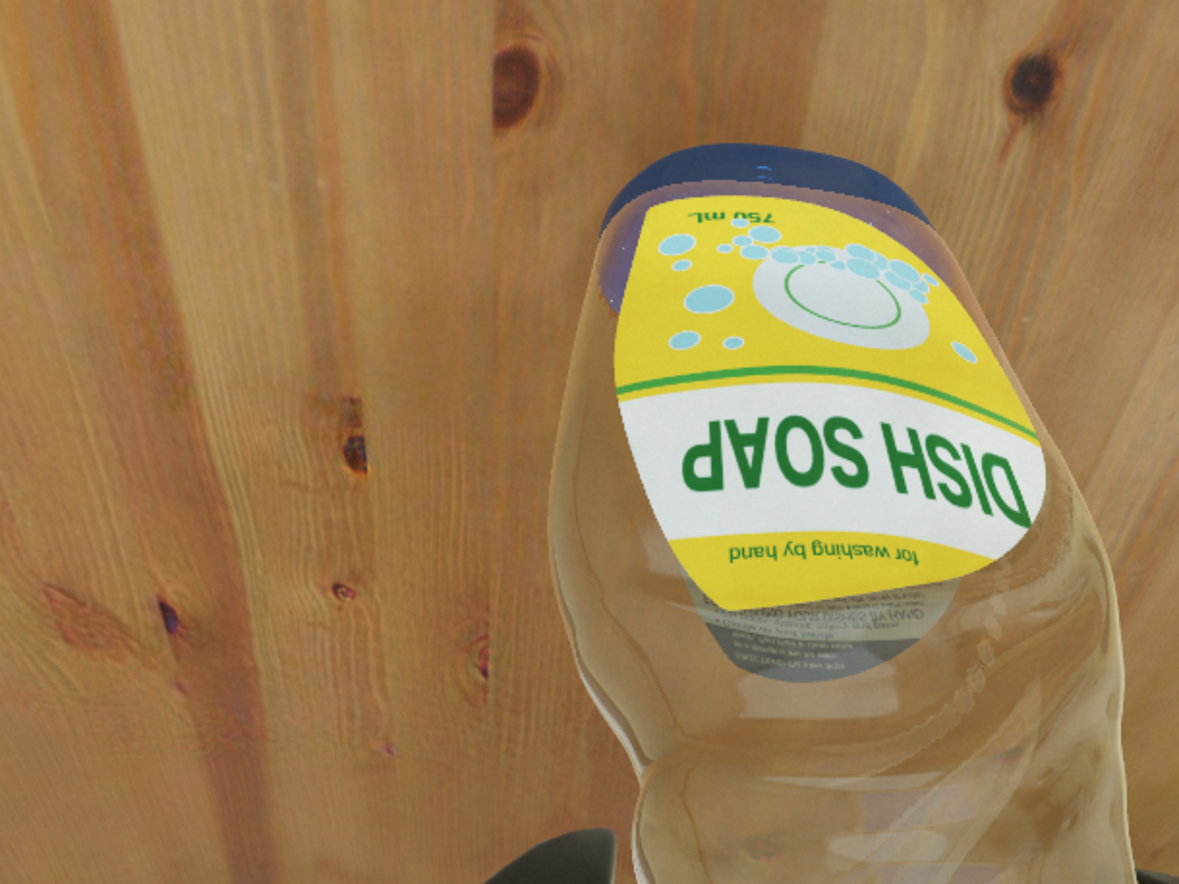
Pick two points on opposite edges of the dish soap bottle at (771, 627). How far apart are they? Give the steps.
Actual span ≈ 8.7 cm
Edge pixels: (570, 642), (1116, 602)
Span in the image = sqrt((1116 - 570)^2 + (642 - 602)^2) = 547 px
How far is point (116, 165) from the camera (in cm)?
28.5
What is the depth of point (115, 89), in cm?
27.2
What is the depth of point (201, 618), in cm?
40.1
